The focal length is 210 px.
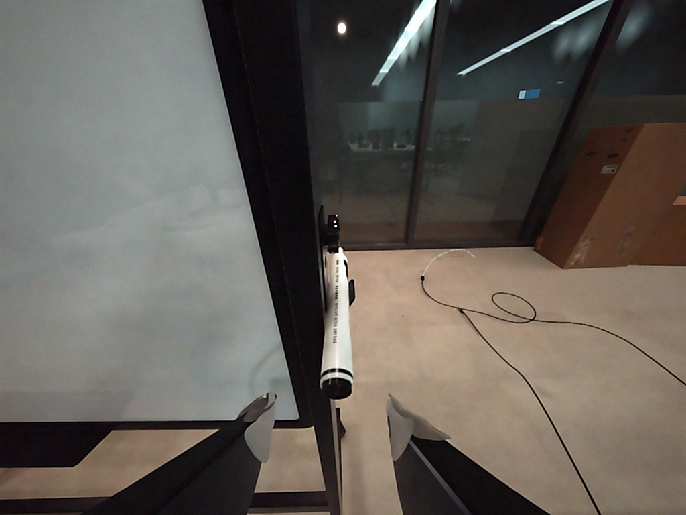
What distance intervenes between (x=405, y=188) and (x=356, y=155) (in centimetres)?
50.7

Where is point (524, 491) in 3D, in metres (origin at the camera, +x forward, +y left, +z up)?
(0.629, -0.549, -0.704)

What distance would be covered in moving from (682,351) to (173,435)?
2.32 meters

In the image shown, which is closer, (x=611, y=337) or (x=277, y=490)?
(x=277, y=490)

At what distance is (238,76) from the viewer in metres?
0.08

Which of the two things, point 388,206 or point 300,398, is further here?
point 388,206

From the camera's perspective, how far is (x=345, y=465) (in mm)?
687

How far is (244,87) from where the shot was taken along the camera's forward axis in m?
0.09

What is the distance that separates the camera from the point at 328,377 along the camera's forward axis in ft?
0.31

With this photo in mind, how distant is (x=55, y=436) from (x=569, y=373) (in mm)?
1551

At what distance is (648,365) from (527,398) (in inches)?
26.67

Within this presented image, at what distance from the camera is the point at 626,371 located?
0.94 m

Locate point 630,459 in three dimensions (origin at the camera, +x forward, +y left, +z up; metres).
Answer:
(0.687, -0.946, -0.663)

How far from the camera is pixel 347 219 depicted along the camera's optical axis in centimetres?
196.2

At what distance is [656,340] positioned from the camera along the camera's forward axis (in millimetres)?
1080

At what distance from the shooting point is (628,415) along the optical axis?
79.4 cm
